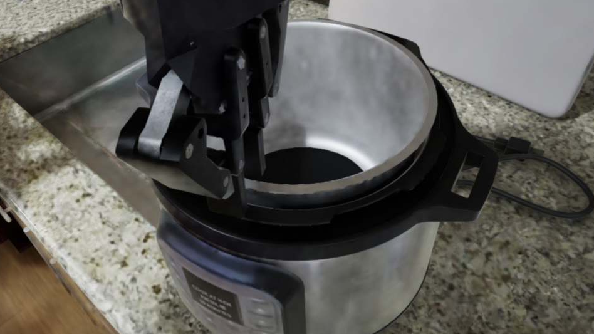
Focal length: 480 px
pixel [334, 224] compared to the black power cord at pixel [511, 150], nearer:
pixel [334, 224]
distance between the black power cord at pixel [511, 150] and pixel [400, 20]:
251 millimetres
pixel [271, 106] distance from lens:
466 millimetres
